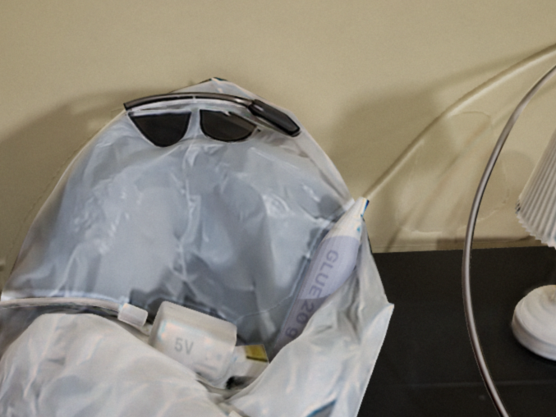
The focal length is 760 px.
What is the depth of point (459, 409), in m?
0.379
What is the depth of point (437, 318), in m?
0.429
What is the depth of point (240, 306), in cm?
40.3
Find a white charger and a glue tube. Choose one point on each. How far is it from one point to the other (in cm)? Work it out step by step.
White charger: pixel (210, 359), depth ≈ 36.3 cm
Glue tube: pixel (322, 265), depth ≈ 38.0 cm
Offset in the image plane ≈ 7.0 cm
Depth offset = 38.0 - 36.3 = 1.7 cm
Straight-line distance = sqrt(offset in the image plane^2 + depth offset^2) = sqrt(7.0^2 + 1.7^2) = 7.2 cm
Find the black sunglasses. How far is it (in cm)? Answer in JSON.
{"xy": [172, 131], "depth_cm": 40.6}
